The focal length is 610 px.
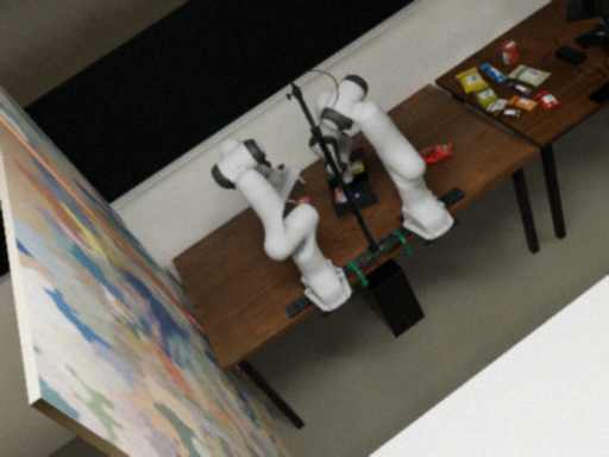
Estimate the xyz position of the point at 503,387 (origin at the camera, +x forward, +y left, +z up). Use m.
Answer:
(2.015, -0.661, -0.527)

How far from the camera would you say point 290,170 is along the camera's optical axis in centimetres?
275.9

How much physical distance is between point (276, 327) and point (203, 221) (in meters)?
0.86

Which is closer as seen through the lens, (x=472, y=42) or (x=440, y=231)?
(x=440, y=231)

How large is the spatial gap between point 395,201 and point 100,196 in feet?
4.42

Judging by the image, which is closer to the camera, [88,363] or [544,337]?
[88,363]

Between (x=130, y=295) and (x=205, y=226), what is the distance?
3.629 ft

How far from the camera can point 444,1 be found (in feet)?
10.00

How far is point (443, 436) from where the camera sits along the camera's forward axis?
199.0cm

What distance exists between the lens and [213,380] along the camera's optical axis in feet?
7.99

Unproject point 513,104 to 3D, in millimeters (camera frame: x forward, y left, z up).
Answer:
(2813, -967, 576)

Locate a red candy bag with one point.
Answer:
(432,157)

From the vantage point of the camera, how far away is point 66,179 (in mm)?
2362

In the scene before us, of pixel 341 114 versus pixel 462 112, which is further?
pixel 462 112

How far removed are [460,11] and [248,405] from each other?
2222 mm

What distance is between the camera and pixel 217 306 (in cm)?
275.1

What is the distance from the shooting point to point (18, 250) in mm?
1402

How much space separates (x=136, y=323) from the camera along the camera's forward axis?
192.8 centimetres
